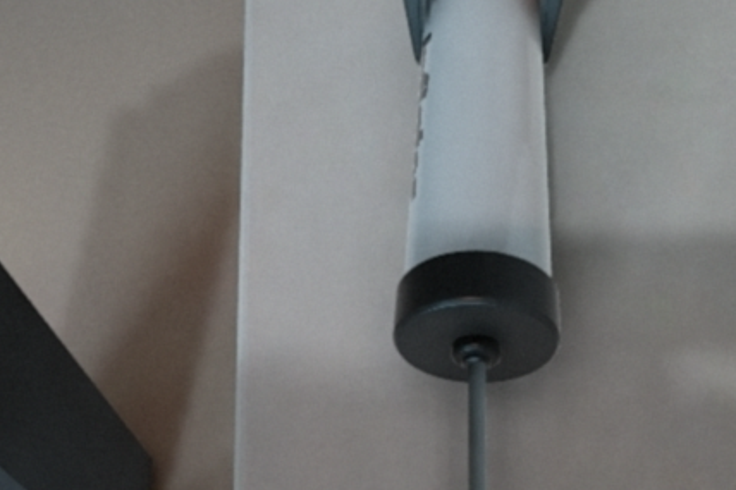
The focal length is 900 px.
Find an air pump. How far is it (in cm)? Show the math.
Position in the image: (482, 324)
Edges: (393, 319), (560, 319)
Span in pixels = 560 − 393 = 167 px
True span ≈ 3.7 cm
Distance = focal length × true span ÷ span in pixels = 900 × 3.7 ÷ 167 = 19.9 cm
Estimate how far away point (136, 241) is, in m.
1.178
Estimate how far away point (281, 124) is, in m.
0.269
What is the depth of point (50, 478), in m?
0.728
